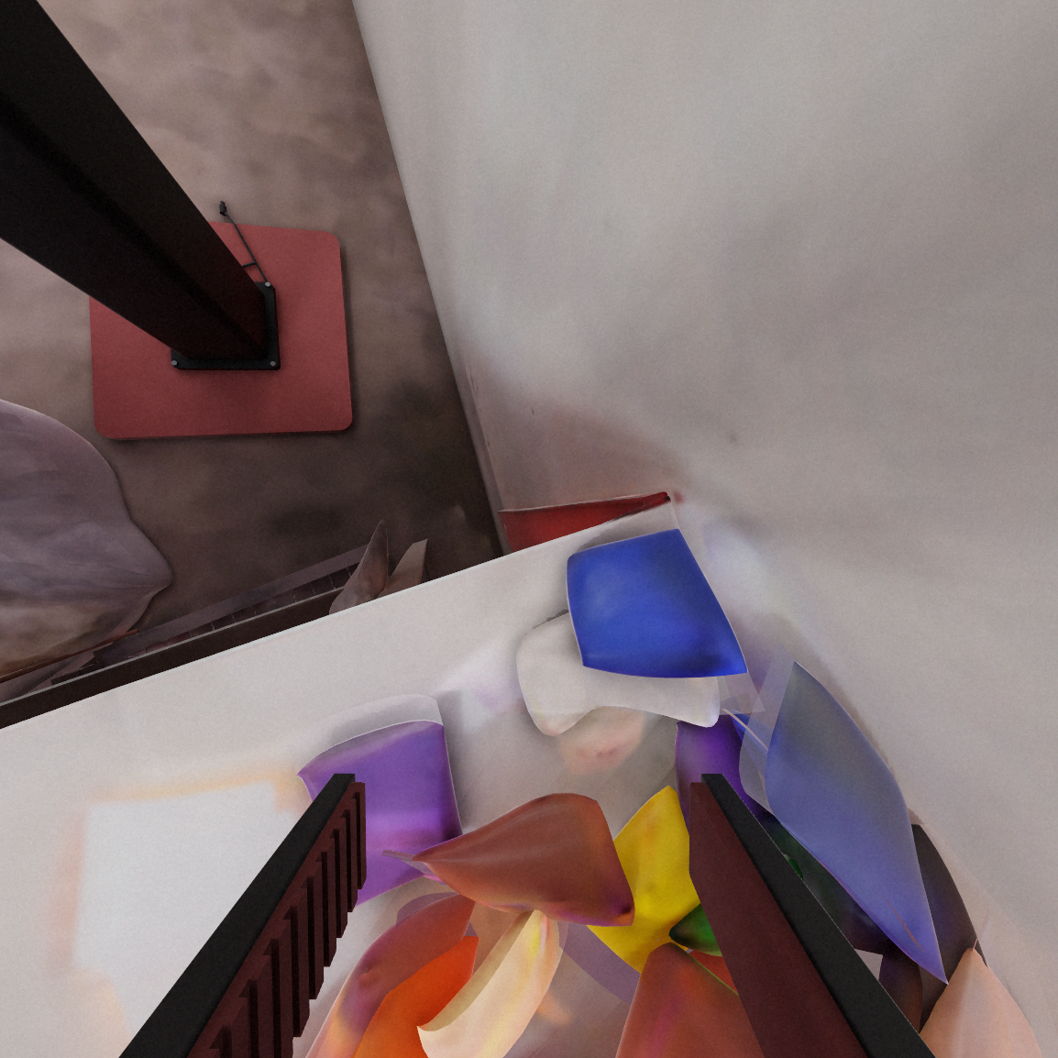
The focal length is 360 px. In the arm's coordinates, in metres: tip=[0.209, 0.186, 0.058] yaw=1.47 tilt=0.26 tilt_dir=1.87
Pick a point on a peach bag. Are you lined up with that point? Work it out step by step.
Peach bag: at (524, 979)
Spot straight below the gripper: (489, 680)
Gap right in the picture ~ 0.005 m
Gap up in the picture ~ -0.070 m
Picture right, in the arm's axes = (cos(yaw), sin(yaw)) = (cos(1.47), sin(1.47)) = (0.101, 0.995)
Picture up, in the arm's axes = (-sin(yaw), cos(yaw)) = (-0.995, 0.101)
Move = gap right * picture right + gap up * picture up = 0.005 * (0.101, 0.995) + (-0.070) * (-0.995, 0.101) = (0.070, -0.002) m
Target = tip + move = (0.209, 0.186) + (0.070, -0.002) = (0.279, 0.184) m
Distance to move = sqrt(0.070**2 + (-0.002)**2) = 0.070 m
Lined up (within 0.02 m)? 0.070 >= 0.02, so no
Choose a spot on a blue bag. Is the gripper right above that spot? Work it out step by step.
Blue bag: at (638, 655)
Spot straight below the gripper: (489, 680)
Gap right in the picture ~ 0.046 m
Gap up in the picture ~ 0.020 m
Picture right, in the arm's axes = (cos(yaw), sin(yaw)) = (cos(1.47), sin(1.47)) = (0.101, 0.995)
Picture up, in the arm's axes = (-sin(yaw), cos(yaw)) = (-0.995, 0.101)
Move = gap right * picture right + gap up * picture up = 0.046 * (0.101, 0.995) + 0.020 * (-0.995, 0.101) = (-0.015, 0.048) m
Target = tip + move = (0.209, 0.186) + (-0.015, 0.048) = (0.194, 0.234) m
Distance to move = sqrt((-0.015)**2 + 0.048**2) = 0.050 m
Lined up (within 0.02 m)? 0.050 >= 0.02, so no
